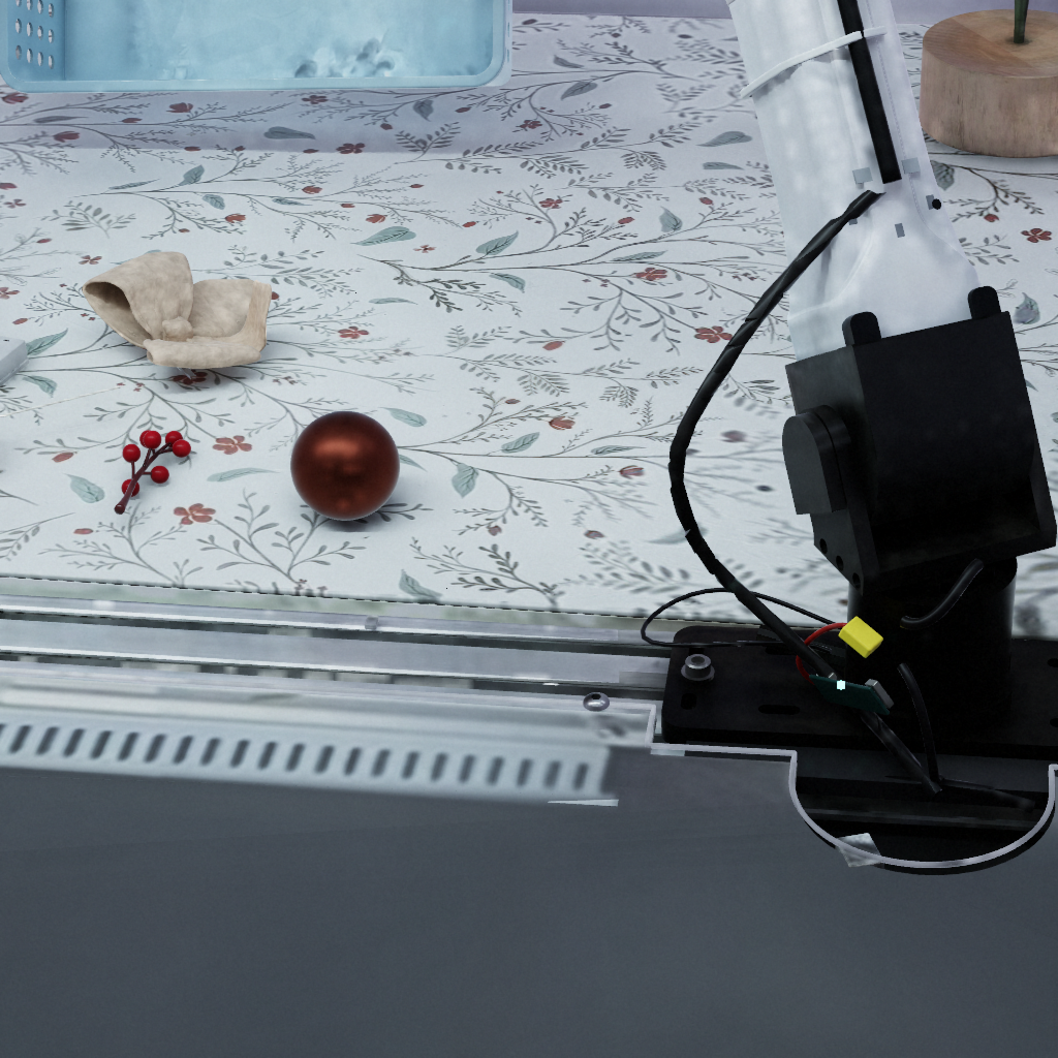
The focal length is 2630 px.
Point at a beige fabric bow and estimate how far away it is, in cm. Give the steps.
Location: (133, 309)
Endpoints: (86, 281), (266, 344)
Size in pixels = √((266 - 86)² + (344 - 281)²) = 191 px
Physical size ≈ 9.5 cm
Distance from the camera = focal length × physical size / size in pixels = 2630 × 9.5 / 191 = 130.8 cm
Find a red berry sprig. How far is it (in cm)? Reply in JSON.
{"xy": [178, 441], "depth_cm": 121.5}
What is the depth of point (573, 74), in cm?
161.8
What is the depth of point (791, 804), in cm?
97.6
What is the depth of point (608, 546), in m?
1.14
